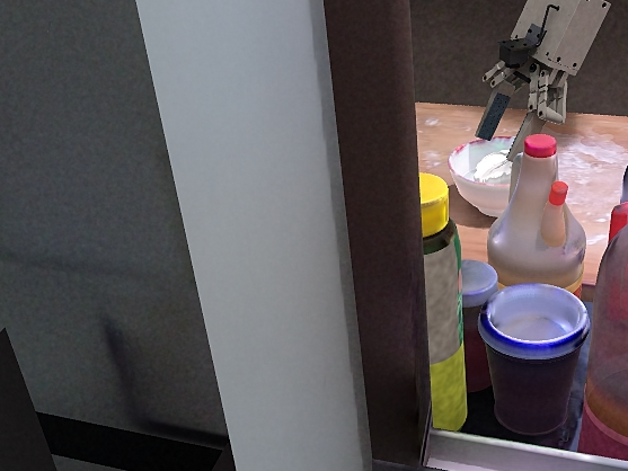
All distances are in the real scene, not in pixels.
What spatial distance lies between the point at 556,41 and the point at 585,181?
21.0 centimetres

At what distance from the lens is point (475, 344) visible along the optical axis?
0.85 metres

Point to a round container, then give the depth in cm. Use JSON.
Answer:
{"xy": [538, 408], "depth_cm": 80.6}

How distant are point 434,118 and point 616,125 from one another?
241 millimetres

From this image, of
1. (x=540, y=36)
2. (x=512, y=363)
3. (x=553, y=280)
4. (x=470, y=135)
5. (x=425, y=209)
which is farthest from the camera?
(x=470, y=135)

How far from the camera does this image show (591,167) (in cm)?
116.3

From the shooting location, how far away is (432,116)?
4.367 ft

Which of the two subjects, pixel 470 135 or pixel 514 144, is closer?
pixel 514 144

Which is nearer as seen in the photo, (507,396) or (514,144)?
(507,396)

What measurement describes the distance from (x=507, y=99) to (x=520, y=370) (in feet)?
1.33

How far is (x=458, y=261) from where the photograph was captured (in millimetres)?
746

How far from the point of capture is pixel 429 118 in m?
1.33

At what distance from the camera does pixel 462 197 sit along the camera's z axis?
1.14 meters

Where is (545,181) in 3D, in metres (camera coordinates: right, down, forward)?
(0.197, -0.046, 0.814)

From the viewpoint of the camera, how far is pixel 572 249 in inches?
32.65

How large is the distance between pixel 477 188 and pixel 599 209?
15.0cm

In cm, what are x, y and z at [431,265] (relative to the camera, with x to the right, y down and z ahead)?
(8.9, 2.3, 72.7)

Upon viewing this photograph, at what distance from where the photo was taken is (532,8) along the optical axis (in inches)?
40.78
